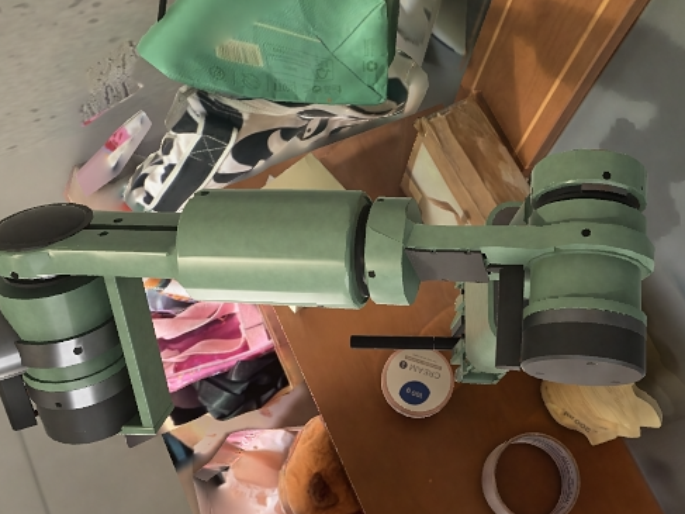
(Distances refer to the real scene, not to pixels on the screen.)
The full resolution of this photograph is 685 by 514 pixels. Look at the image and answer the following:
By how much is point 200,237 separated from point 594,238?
0.636ft

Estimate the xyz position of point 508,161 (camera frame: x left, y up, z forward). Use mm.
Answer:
(-160, 92, 827)

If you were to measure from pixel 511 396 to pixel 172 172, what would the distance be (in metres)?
0.431

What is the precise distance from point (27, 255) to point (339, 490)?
506 mm

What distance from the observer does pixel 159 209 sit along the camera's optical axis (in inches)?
37.17

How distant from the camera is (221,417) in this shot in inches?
44.71

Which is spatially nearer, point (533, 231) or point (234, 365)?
point (533, 231)

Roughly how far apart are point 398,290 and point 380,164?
0.575 m

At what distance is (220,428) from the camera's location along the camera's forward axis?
3.958 ft

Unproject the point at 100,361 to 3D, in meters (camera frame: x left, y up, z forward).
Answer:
(0.144, -0.062, 0.513)

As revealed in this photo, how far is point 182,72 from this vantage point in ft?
2.840

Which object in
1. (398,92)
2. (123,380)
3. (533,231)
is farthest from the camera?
(398,92)

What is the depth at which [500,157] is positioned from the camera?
0.828 metres

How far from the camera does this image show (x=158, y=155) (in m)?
0.932

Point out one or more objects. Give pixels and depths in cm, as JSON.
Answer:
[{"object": "green bag", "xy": [258, 6], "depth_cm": 81.0}]

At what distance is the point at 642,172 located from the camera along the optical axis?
41.1 cm

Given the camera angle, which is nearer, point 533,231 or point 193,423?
point 533,231

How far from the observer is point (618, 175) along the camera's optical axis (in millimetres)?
402
